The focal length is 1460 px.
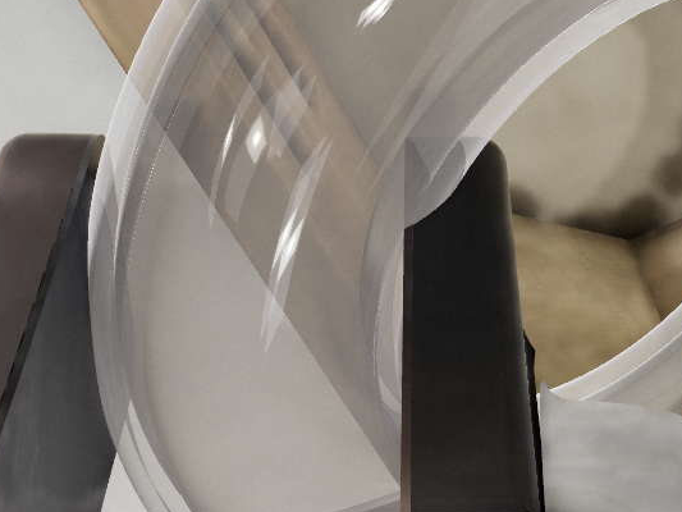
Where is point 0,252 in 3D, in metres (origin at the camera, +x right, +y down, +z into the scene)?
(-0.020, 0.000, 0.089)

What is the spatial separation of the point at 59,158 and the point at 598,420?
0.041 metres

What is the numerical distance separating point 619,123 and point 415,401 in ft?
0.492

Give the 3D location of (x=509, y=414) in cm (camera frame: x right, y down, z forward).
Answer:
(0.9, 0.8, 7.6)

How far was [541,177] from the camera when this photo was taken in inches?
8.81

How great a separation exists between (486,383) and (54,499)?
2.8cm

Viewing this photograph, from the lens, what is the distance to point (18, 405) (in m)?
0.080

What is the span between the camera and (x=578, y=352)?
19.9 cm

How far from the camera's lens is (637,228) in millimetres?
229

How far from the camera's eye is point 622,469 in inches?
2.97

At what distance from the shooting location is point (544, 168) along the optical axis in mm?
223

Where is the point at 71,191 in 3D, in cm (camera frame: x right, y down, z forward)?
(-1.7, -0.4, 9.4)

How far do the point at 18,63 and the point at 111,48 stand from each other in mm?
64

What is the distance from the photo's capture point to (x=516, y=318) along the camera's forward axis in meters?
0.083

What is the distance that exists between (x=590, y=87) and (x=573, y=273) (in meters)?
0.028

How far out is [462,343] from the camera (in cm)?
8.0

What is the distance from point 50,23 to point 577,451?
15.0 cm

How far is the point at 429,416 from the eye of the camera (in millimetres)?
76
